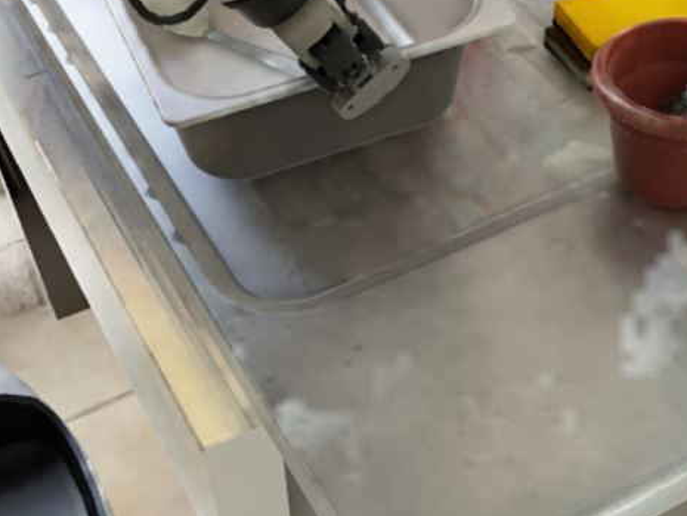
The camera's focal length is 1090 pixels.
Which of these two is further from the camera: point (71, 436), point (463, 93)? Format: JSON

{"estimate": "point (71, 436)"}

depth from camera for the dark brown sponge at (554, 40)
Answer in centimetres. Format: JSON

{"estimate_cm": 93.1}

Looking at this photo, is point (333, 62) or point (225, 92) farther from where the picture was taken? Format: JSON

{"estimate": "point (225, 92)"}

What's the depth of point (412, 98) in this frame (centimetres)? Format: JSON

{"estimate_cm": 81.4}

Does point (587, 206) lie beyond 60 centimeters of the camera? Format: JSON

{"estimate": true}

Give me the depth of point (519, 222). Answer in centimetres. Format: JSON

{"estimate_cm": 79.2}

